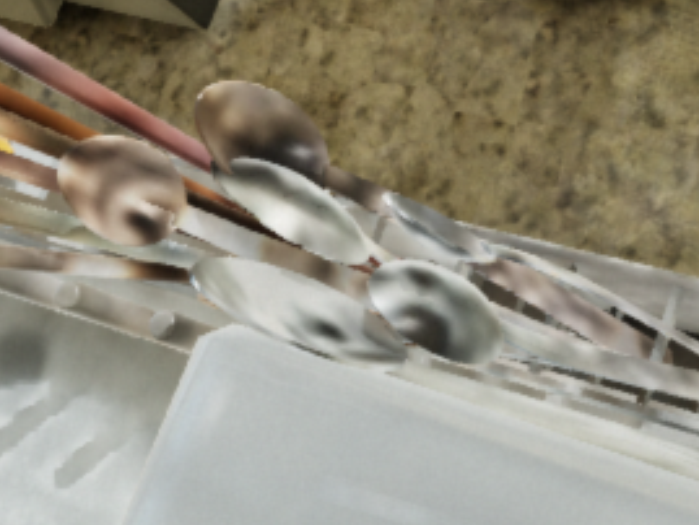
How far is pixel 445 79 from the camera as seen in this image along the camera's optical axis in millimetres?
525

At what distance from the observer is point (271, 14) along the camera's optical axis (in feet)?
1.878

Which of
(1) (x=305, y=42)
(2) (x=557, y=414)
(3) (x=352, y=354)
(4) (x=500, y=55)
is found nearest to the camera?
(3) (x=352, y=354)

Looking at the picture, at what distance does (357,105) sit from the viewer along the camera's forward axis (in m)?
0.540

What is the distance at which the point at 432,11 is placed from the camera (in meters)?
0.536

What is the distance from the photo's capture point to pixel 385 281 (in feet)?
0.965

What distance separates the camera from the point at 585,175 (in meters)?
0.488

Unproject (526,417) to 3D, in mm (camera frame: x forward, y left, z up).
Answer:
(417, -58, -51)

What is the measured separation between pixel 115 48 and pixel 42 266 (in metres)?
0.291

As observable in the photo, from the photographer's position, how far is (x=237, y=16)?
58.0cm

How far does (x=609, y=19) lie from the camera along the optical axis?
0.500m

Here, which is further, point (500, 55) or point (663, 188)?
point (500, 55)

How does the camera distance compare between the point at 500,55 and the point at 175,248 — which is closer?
the point at 175,248

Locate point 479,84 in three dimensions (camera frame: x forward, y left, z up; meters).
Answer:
(0.518, -0.053, 0.073)

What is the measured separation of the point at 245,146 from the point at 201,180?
16.1 cm

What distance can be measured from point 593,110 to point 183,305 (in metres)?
0.176

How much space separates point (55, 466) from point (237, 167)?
28.3 cm
